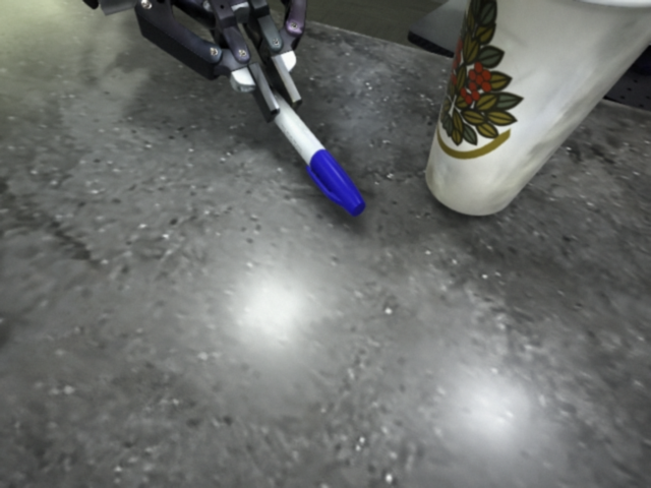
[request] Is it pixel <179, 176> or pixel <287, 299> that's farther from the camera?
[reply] pixel <179, 176>
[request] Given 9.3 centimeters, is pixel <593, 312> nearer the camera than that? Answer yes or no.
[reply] no
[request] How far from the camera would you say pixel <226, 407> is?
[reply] 19.3 centimeters
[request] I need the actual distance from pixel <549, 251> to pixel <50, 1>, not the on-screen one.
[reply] 55.5 centimeters
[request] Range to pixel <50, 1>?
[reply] 40.8 centimeters
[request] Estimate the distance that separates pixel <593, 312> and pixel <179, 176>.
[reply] 29.4 centimeters
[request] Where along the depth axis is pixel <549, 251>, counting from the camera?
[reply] 24.9 centimeters
